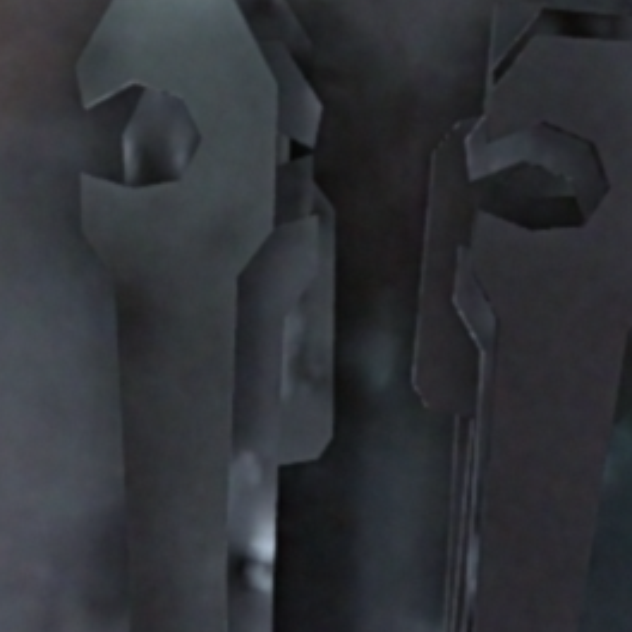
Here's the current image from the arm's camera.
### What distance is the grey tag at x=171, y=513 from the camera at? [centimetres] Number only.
11.4

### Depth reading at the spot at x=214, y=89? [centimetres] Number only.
10.9

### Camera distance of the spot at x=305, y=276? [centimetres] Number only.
11.4

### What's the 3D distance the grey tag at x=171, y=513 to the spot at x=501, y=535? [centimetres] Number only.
4.0

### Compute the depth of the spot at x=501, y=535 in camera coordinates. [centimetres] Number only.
11.8

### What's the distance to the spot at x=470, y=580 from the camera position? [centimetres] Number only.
12.0

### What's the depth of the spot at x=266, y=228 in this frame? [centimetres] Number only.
11.1

